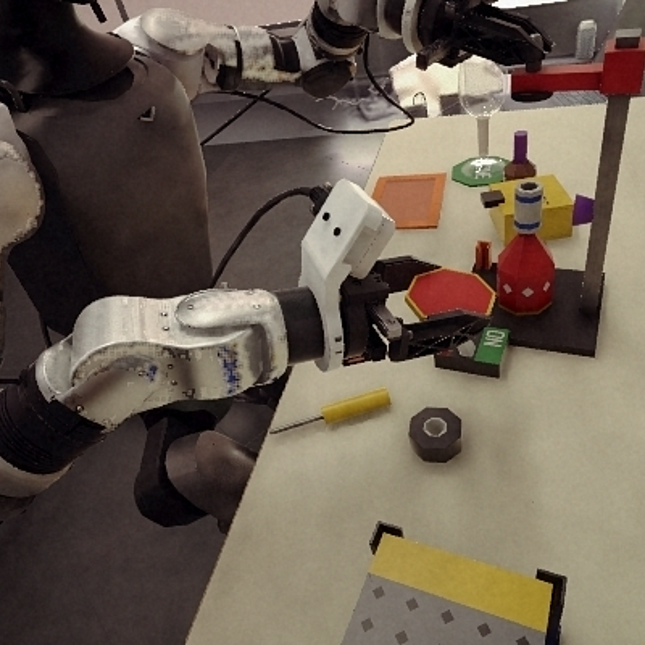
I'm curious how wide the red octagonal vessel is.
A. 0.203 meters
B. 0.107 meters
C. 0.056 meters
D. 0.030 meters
C
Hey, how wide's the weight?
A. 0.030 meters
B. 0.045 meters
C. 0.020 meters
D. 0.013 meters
B
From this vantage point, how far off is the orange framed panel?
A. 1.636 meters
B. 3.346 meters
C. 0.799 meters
C
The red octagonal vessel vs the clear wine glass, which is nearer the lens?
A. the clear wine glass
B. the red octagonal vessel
B
